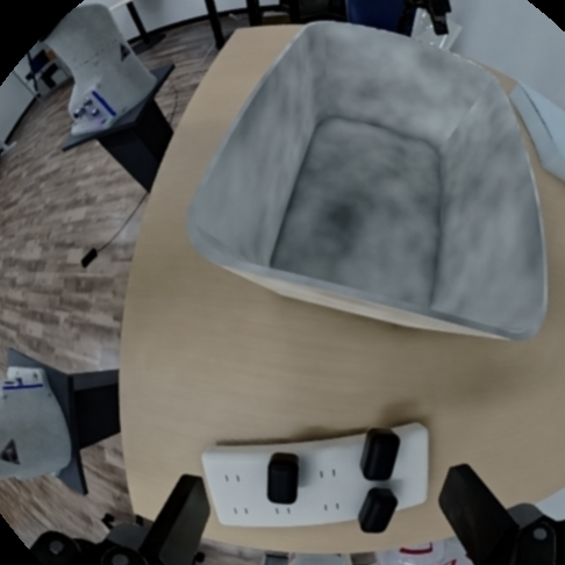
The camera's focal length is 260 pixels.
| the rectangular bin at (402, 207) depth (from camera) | 27 centimeters. |
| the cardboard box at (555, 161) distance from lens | 24 centimeters. |
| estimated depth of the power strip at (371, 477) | 16 centimeters. |
